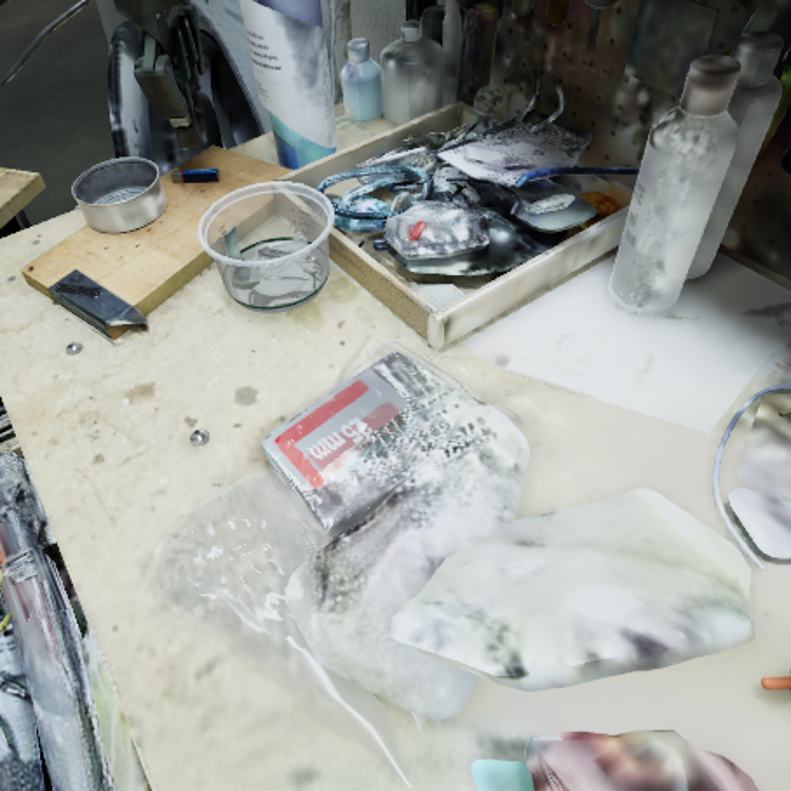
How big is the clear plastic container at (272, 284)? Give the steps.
Physical size ≈ 10.6 cm
Opposite edges: (202, 247), (329, 247)
Size in the image = 329 - 202 = 127 px
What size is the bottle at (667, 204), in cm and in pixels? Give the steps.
Physical size ≈ 18.5 cm
Opposite edges: (627, 309), (725, 55)
Size in the image = √((725 - 627)² + (309 - 55)²) = 272 px
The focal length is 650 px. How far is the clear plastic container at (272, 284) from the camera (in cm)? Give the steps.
Distance from the camera = focal length × physical size / size in the image = 650 × 10.6 / 127 = 54.3 cm
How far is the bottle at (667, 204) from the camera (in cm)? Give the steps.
Distance from the camera = focal length × physical size / size in the image = 650 × 18.5 / 272 = 44.2 cm
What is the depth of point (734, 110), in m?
0.430
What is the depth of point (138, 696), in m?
0.369
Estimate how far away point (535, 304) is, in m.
0.544
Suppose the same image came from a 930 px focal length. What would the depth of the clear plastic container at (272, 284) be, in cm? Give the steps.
Distance from the camera = focal length × physical size / size in the image = 930 × 10.6 / 127 = 77.6 cm
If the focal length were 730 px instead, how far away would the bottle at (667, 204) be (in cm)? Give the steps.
Distance from the camera = focal length × physical size / size in the image = 730 × 18.5 / 272 = 49.7 cm
